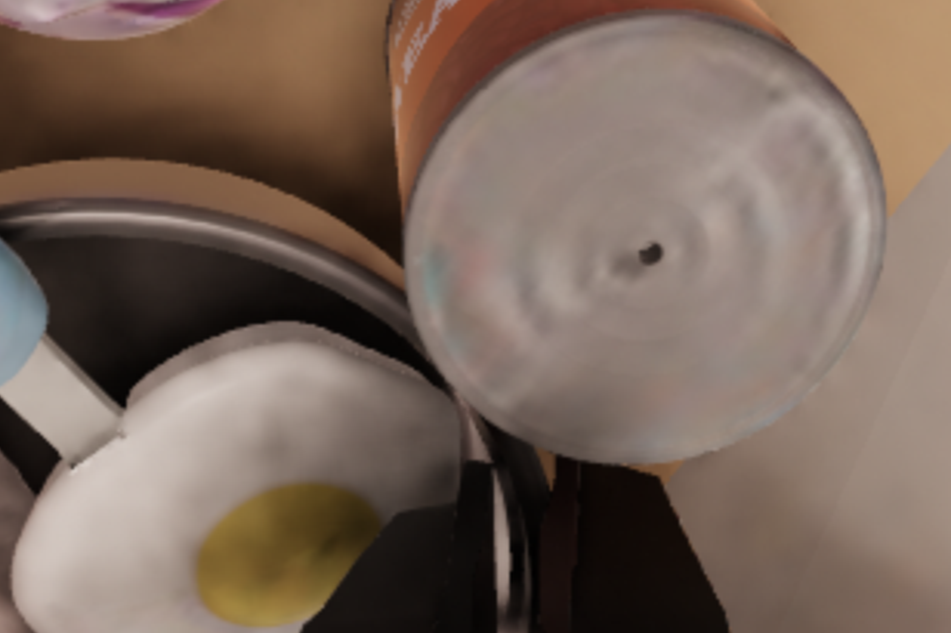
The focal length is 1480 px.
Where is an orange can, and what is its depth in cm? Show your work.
Position in the image: (631, 245)
Opposite edges: (426, 346), (768, 18)
Size in the image = sqrt((768 - 426)^2 + (346 - 18)^2) = 474 px
Physical size ≈ 4.2 cm
Distance from the camera = focal length * physical size / size in the image = 1480 * 4.2 / 474 = 13.1 cm
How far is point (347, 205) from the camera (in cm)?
19.2
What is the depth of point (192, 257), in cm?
17.2
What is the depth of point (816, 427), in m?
0.20
